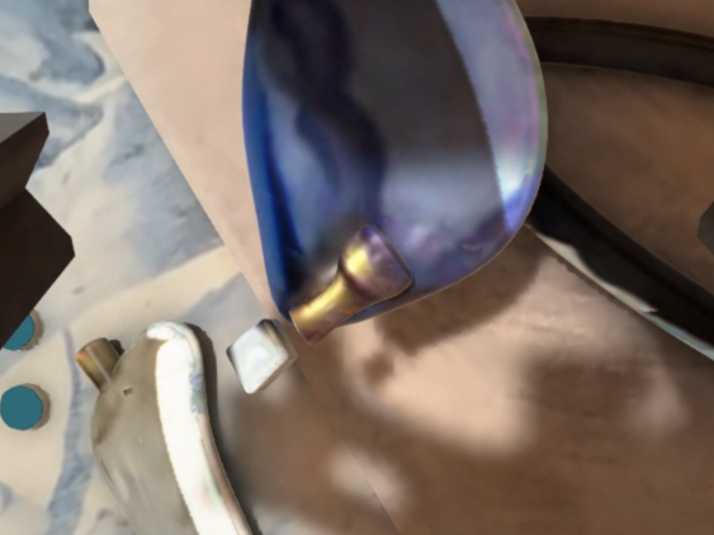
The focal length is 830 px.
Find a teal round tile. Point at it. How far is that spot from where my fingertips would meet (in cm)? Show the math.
Where the fingertips would meet: pixel (382, 140), depth ≈ 12.0 cm
Teal round tile: pixel (15, 406), depth ≈ 24.9 cm
Ahead = object depth - fingertip depth = 24.9 - 12.0 = 12.9 cm
Right of the fingertips ≈ -11.2 cm
Down from the fingertips ≈ 5.7 cm
Distance = √(ahead² + right² + down²) = √(12.9² + (-11.2)² + 5.7²) = 18.0 cm
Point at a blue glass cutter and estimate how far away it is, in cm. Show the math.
Pixel: (433, 102)
Edges: (247, 166), (544, 166)
Span in the image = 544 - 247 = 297 px
Actual span ≈ 5.1 cm
Depth = focal length · actual span / span in the image = 830 · 5.1 / 297 = 14.3 cm
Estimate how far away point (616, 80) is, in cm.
22.5
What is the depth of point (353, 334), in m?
0.238
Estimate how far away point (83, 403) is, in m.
0.253
